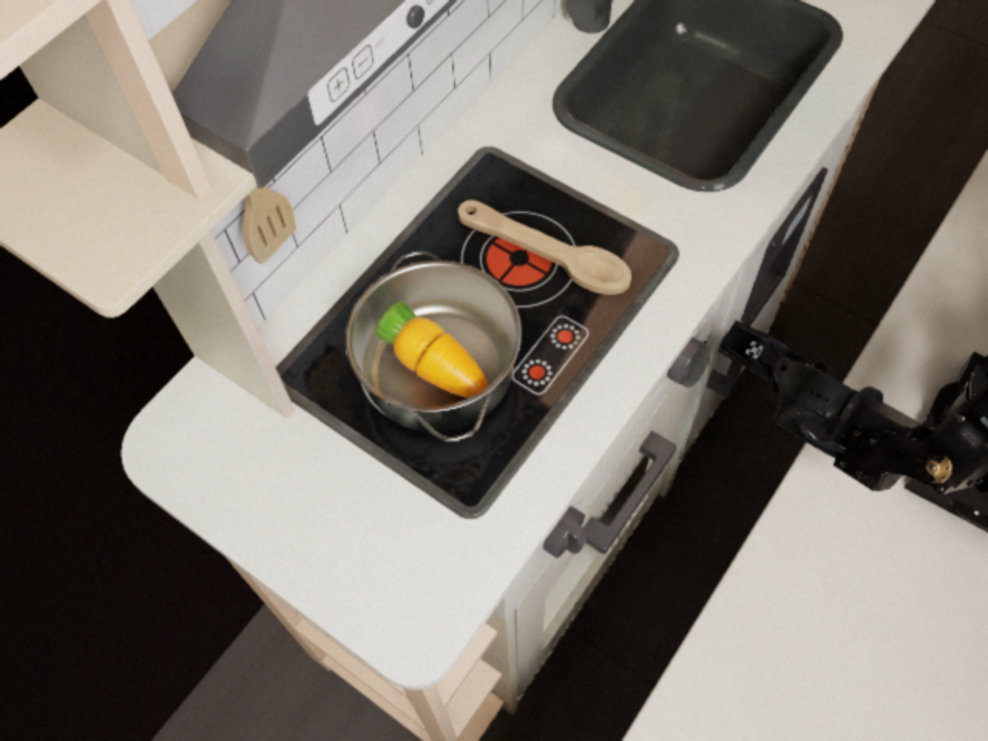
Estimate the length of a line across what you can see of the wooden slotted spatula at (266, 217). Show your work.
True size ≈ 4.0 cm
Endpoints: (244, 242), (285, 197)
Apparent size = sqrt((285 - 244)^2 + (242 - 197)^2) = 61 px
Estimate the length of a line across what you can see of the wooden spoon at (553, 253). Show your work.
True size ≈ 14.5 cm
Endpoints: (458, 217), (629, 282)
Apparent size = sqrt((629 - 458)^2 + (282 - 217)^2) = 183 px
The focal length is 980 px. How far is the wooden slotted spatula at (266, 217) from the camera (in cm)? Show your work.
Depth = focal length * true size / apparent size = 980 * 4.0 / 61 = 64.3 cm
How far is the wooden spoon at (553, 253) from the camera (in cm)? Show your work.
Depth = focal length * true size / apparent size = 980 * 14.5 / 183 = 77.7 cm
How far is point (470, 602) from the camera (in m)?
0.632
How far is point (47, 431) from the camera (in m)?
1.314
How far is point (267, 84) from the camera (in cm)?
45.7
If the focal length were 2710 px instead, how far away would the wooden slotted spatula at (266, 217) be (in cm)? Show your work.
Depth = focal length * true size / apparent size = 2710 * 4.0 / 61 = 177.7 cm
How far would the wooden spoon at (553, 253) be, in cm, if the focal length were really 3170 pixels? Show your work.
Depth = focal length * true size / apparent size = 3170 * 14.5 / 183 = 251.2 cm
